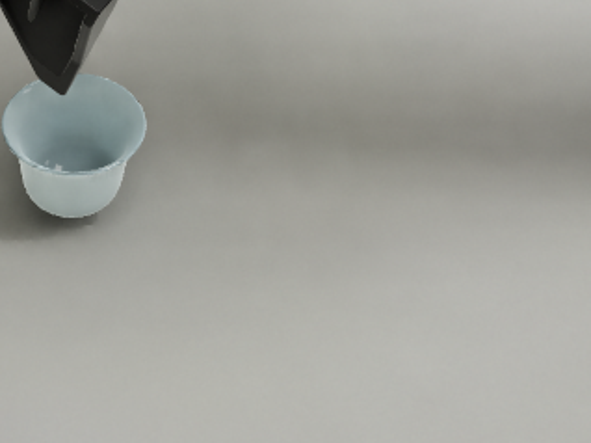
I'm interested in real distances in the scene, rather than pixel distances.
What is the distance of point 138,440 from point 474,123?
0.218 metres

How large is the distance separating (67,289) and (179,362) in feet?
0.184

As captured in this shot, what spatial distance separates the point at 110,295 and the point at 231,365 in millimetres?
58

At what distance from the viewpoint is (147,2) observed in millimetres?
1114

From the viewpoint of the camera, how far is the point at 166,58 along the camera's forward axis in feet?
3.580

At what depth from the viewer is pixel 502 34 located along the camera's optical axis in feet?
3.654

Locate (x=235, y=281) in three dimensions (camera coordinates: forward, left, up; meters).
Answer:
(1.010, 0.024, -0.024)

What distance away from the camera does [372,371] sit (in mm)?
984

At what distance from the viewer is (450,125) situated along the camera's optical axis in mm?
1075

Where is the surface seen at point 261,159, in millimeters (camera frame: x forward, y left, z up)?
(1055, 14, 26)

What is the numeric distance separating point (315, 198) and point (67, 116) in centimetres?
10.5

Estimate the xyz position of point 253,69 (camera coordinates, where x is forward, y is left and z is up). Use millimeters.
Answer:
(1090, 18, 64)

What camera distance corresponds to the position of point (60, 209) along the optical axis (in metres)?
1.011

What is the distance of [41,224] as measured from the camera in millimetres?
1024

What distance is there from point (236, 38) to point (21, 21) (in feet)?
0.631

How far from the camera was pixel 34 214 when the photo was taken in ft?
3.370

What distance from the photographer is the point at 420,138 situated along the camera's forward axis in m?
1.069

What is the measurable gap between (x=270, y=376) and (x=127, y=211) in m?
0.101
